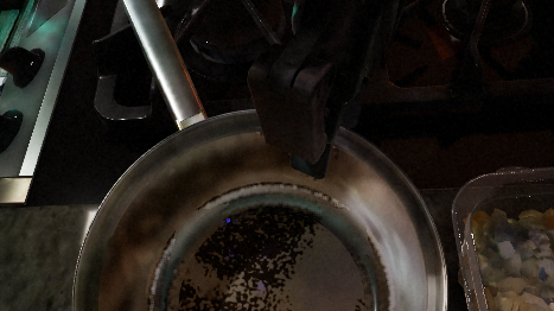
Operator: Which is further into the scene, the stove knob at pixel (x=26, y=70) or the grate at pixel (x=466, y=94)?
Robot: The stove knob
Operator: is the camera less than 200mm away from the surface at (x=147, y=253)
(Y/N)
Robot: N
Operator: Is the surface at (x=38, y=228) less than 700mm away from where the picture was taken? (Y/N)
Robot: Y
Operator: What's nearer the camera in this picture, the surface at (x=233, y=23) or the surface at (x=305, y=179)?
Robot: The surface at (x=305, y=179)
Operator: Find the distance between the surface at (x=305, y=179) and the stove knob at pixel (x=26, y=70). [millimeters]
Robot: 315mm
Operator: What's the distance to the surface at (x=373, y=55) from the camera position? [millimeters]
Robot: 231mm
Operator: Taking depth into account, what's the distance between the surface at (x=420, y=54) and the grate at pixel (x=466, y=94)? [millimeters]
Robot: 77mm
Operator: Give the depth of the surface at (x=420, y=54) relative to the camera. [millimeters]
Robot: 380mm
